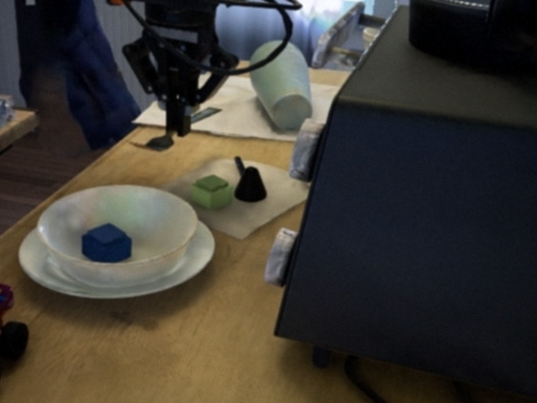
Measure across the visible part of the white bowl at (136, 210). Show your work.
True span: about 13.0 cm
Edges: (38, 236), (194, 236)
Span in pixels = 194 - 38 = 156 px
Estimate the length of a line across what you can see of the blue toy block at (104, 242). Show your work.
True span: about 4.4 cm
Edges: (81, 242), (131, 242)
Span in pixels = 131 - 81 = 50 px
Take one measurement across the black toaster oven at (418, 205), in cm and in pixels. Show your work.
True span: about 21.5 cm
Edges: (396, 365), (440, 59)
Span in pixels = sqrt((440 - 396)^2 + (365 - 59)^2) = 309 px
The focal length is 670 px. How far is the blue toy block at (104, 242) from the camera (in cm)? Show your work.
Distance = focal length * true span / span in pixels = 670 * 4.4 / 50 = 59.0 cm
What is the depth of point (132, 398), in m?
0.46
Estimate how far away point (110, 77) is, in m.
1.20
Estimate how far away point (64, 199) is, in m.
0.62
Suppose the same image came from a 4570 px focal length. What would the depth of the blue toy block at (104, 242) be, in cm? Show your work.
Distance = focal length * true span / span in pixels = 4570 * 4.4 / 50 = 402.2 cm
